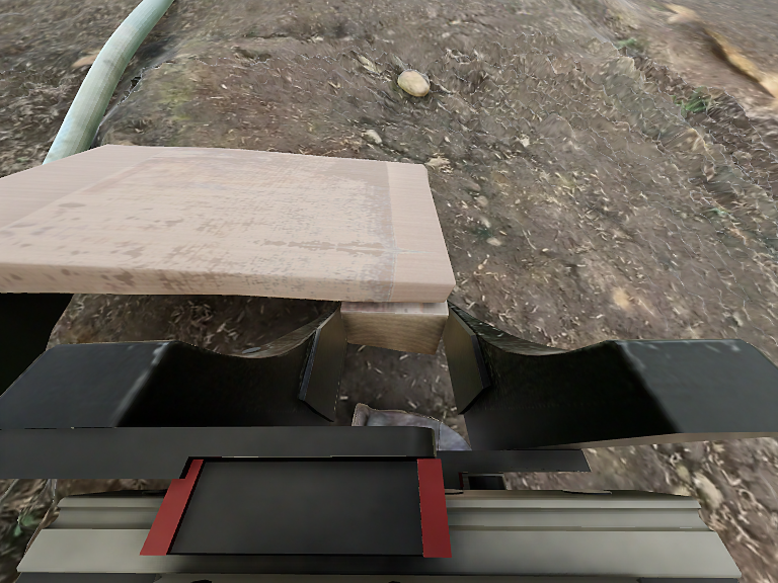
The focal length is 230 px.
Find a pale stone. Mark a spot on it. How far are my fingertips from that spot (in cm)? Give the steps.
Where the fingertips would meet: at (393, 300), depth ≈ 14.4 cm
Pale stone: at (415, 86), depth ≈ 36.4 cm
Forward = object depth - fingertip depth = 36.4 - 14.4 = 22.0 cm
Right of the fingertips ≈ 4.1 cm
Down from the fingertips ≈ -33.6 cm
Straight-line distance = sqrt(forward^2 + right^2 + down^2) = sqrt(22.0^2 + 4.1^2 + (-33.6)^2) = 40.4 cm
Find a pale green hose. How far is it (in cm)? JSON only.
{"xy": [132, 34], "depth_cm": 35.9}
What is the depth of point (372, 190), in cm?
18.0
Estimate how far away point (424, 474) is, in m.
0.026
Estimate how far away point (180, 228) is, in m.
0.127
